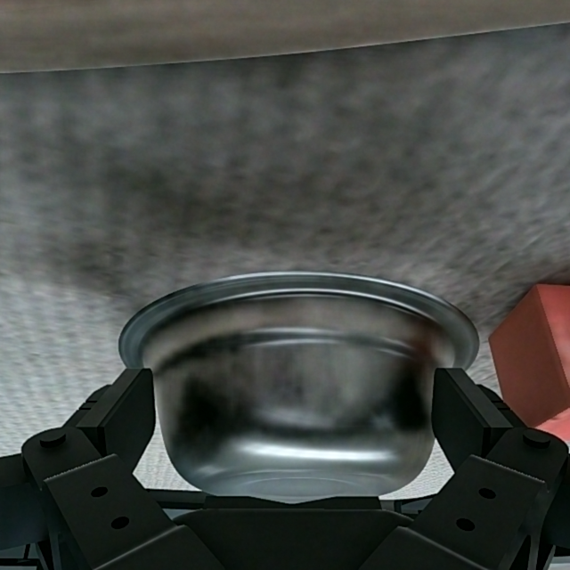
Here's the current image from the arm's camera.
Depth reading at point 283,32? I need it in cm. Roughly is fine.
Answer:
about 6 cm
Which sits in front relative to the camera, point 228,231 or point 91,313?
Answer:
point 228,231
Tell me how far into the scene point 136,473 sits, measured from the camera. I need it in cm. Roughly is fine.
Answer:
about 38 cm
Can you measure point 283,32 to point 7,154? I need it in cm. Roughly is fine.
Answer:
about 7 cm
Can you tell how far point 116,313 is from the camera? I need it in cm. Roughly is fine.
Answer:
about 15 cm
